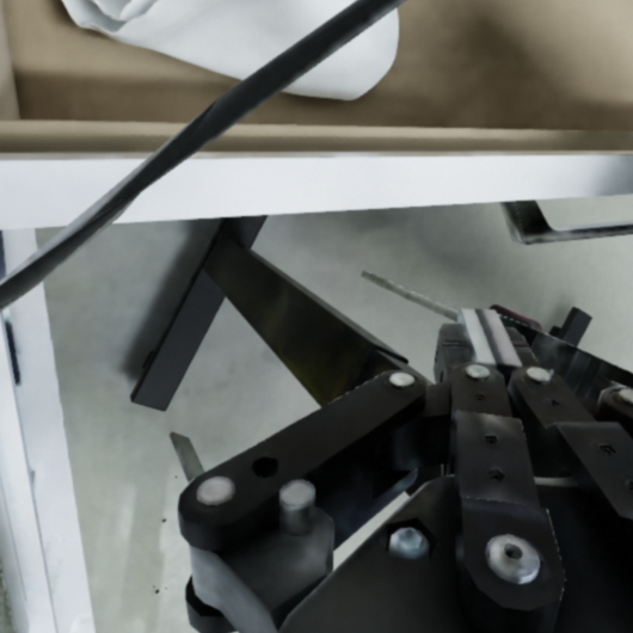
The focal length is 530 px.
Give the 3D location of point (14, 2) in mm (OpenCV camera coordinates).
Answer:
(-146, -153, 257)

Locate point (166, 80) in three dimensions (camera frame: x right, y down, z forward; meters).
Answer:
(-0.083, -0.132, 0.292)

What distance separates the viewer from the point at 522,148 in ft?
0.785

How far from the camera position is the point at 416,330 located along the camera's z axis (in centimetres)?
131.9

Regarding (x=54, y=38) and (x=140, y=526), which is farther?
(x=140, y=526)

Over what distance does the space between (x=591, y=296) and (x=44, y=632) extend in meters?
1.507

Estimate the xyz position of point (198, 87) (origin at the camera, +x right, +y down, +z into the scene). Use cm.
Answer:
(-6.7, -13.1, 29.9)

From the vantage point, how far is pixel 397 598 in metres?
0.072

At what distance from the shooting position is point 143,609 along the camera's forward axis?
1262 millimetres

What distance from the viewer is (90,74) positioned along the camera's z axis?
0.912 ft

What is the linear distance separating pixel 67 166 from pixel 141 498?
3.782 ft

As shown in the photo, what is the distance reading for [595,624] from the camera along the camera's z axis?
2.70 inches

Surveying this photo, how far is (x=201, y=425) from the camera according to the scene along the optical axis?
1.174 metres

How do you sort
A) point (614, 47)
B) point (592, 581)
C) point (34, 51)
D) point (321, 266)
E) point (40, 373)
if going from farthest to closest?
point (321, 266) → point (40, 373) → point (614, 47) → point (34, 51) → point (592, 581)

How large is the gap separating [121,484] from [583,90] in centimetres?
110.0

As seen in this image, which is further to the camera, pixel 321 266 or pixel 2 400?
pixel 321 266

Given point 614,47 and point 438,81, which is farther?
point 614,47

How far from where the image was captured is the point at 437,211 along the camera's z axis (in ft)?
4.055

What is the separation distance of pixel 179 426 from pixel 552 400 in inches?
43.96

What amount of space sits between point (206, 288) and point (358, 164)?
2.810ft

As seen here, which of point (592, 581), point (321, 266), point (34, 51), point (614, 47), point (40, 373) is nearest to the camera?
point (592, 581)

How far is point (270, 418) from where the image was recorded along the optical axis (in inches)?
48.62

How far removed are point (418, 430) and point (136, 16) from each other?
0.227 metres
